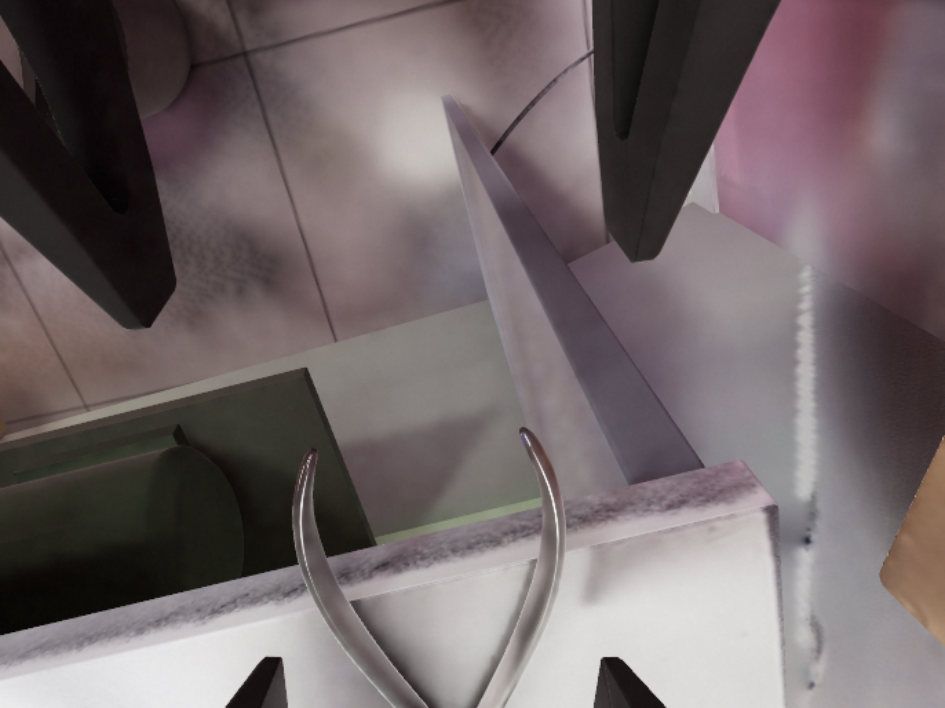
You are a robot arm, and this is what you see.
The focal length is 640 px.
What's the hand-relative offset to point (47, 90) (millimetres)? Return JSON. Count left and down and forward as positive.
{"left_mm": 53, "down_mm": -94, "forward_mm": 14}
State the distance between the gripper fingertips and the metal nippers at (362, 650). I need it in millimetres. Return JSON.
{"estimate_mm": 16}
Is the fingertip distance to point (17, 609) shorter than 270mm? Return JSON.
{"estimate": false}
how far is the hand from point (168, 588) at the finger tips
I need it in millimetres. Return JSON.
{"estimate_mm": 367}
